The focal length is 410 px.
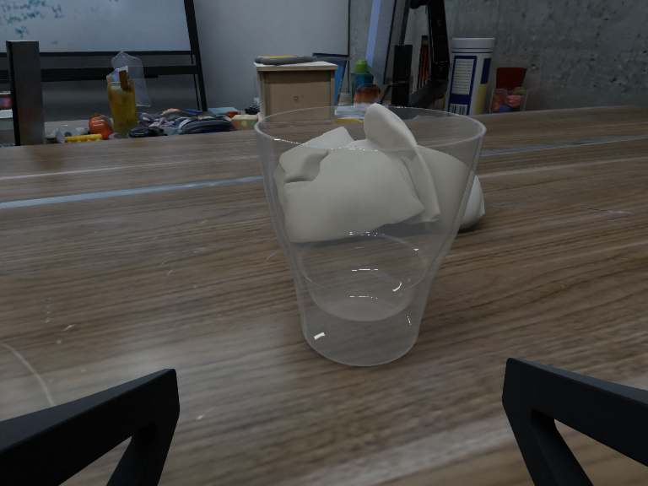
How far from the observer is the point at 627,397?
0.224 feet

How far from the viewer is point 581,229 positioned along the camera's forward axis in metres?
0.33

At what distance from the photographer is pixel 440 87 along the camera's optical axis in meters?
0.95

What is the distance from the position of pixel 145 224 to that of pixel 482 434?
0.959 ft

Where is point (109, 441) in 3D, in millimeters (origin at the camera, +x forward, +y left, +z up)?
(78, 41, -38)

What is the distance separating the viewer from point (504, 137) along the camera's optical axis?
0.63m

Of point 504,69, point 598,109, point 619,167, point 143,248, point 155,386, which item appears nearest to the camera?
point 155,386

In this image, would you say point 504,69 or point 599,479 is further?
point 504,69

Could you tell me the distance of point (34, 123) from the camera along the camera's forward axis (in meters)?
0.81

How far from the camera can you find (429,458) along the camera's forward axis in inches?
5.93

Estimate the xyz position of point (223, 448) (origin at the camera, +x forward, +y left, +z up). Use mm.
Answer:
(155, 38, -78)

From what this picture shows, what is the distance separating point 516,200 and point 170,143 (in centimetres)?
47.9

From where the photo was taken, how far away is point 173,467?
0.486 feet

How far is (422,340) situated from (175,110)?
1084 millimetres

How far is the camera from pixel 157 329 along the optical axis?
0.22 meters

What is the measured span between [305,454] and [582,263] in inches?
9.09

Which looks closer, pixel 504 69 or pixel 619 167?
pixel 619 167
